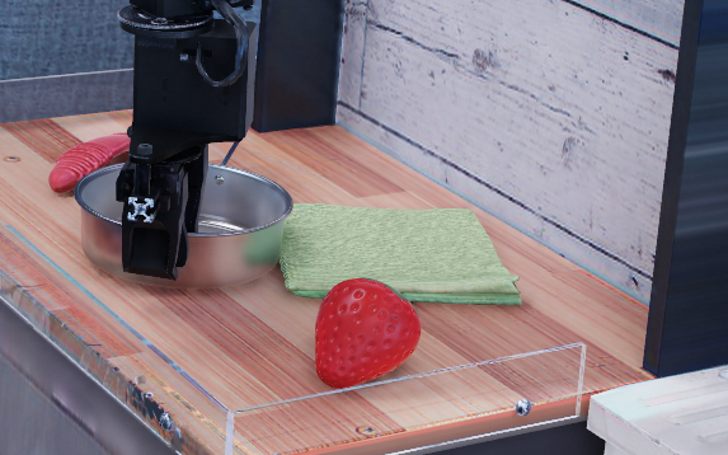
* **the red strawberry at (370, 347) observed depth:** 90.7 cm
* **camera-to-point (165, 310) distance:** 97.8 cm
* **the red strawberry at (370, 347) ↔ point (536, 318) distance:** 11.8 cm
* **range to point (422, 17):** 114.7 cm
* **viewer distance to point (215, 158):** 116.7 cm
* **distance from point (215, 158) to point (245, 225):** 10.6 cm
* **camera range to point (522, 342):** 97.3 cm
* **point (245, 225) observed depth:** 106.9 cm
